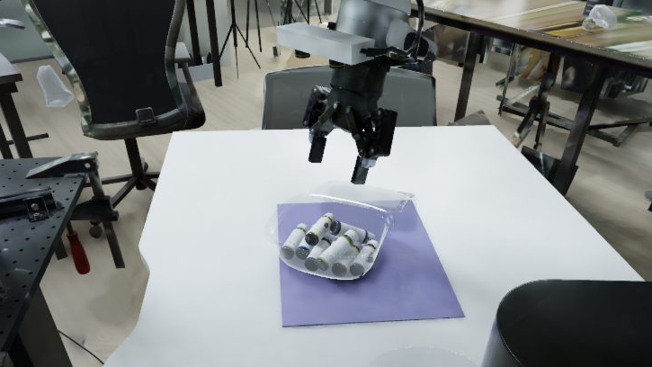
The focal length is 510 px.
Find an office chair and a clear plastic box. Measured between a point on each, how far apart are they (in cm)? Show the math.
Office chair: pixel (99, 39), depth ≈ 173.1 cm
Clear plastic box: pixel (336, 194), depth ≈ 91.9 cm
Gap across the image ≈ 103.2 cm
Depth gap = 173.1 − 91.9 = 81.2 cm
Total distance = √(gap across the image² + depth gap²) = √(103.2² + 81.2²) = 131.3 cm
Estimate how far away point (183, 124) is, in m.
1.922
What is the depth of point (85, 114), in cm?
179.7
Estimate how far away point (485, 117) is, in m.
2.463
